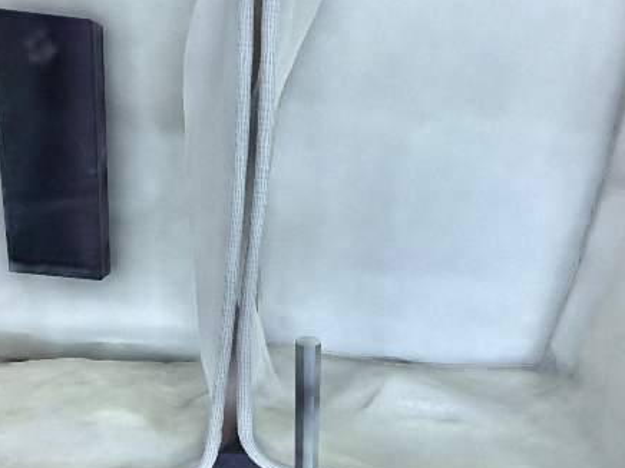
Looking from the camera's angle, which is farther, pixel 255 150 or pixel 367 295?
pixel 367 295

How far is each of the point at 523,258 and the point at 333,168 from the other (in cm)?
14.4

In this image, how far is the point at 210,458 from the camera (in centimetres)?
23.5

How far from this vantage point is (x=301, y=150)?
0.341 meters

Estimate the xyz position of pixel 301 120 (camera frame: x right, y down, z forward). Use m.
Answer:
(-0.007, -0.069, 0.337)

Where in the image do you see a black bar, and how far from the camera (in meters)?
(52, 49), 0.303 meters

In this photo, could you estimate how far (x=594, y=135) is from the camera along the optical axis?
347 mm

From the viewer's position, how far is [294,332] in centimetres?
36.1

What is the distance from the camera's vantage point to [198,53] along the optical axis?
0.241m

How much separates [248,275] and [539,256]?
227mm

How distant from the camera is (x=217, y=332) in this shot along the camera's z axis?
0.781 ft

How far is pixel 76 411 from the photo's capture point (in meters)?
0.276

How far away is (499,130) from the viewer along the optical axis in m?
0.344

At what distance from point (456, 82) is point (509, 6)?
5.0 cm

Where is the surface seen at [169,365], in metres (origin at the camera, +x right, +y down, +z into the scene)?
(-0.100, 0.093, 0.355)

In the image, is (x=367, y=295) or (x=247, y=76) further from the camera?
(x=367, y=295)
